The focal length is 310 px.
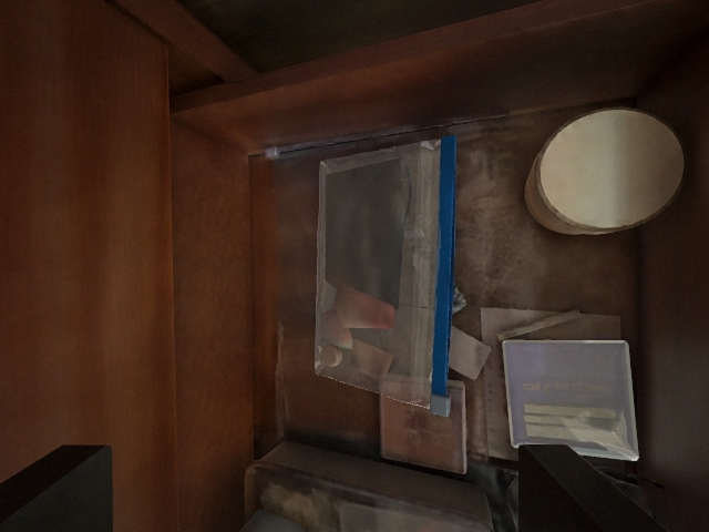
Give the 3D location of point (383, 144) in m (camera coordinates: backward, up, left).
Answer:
(-0.265, 0.104, -0.025)

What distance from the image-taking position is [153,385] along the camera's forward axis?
0.574 ft

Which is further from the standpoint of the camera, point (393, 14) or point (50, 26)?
point (393, 14)

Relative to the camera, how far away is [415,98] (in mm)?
205

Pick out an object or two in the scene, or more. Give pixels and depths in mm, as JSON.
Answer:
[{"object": "shallow rectangular container", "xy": [556, 387], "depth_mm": 216}, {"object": "thin flat rectangular sheet", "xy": [504, 318], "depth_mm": 233}, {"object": "clear zippered pouch", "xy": [388, 299], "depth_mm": 236}, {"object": "short round container", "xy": [550, 215], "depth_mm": 183}]

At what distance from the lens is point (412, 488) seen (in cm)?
24.1

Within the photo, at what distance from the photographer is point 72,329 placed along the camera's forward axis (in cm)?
13.9

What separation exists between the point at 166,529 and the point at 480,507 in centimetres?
20.7

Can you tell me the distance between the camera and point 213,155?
0.880 ft

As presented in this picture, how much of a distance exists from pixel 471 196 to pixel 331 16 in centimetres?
19.6

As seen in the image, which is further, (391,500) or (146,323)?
(391,500)

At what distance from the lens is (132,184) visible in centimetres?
16.5

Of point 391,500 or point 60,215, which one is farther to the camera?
point 391,500

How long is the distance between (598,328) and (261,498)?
0.974 feet

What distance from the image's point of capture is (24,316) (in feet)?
0.41

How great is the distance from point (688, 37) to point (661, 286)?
129 mm

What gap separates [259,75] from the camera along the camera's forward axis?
0.20 metres

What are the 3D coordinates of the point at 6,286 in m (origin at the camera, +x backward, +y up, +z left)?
(-0.119, -0.008, 0.135)
